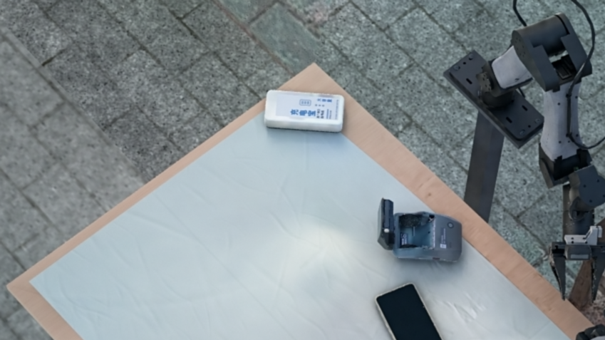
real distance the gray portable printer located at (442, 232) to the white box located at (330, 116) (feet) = 1
